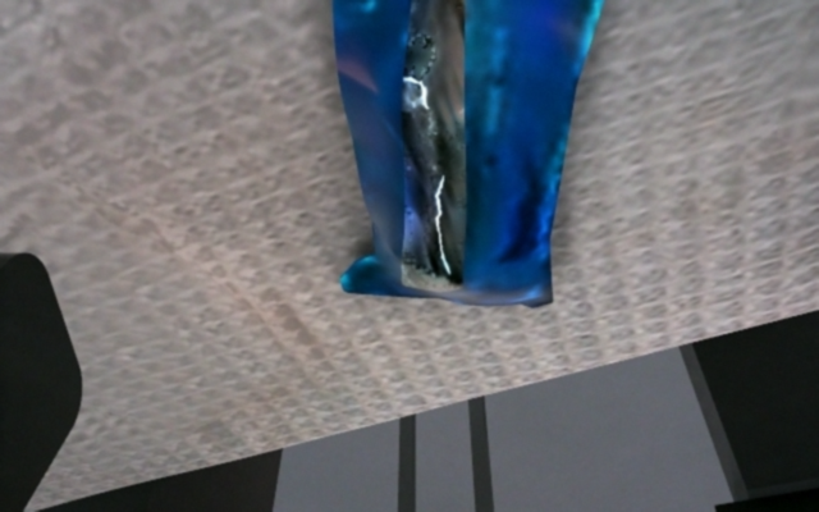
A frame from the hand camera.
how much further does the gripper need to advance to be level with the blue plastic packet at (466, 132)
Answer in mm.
60
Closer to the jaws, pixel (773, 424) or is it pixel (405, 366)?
pixel (405, 366)
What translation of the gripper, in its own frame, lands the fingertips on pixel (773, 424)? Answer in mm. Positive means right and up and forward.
(166, -185, 161)
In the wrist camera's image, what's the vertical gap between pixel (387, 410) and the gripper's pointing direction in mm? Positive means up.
-136
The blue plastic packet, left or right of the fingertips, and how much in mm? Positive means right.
6
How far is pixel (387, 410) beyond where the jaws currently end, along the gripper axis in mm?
120
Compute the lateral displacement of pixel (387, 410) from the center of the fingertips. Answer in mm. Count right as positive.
-14
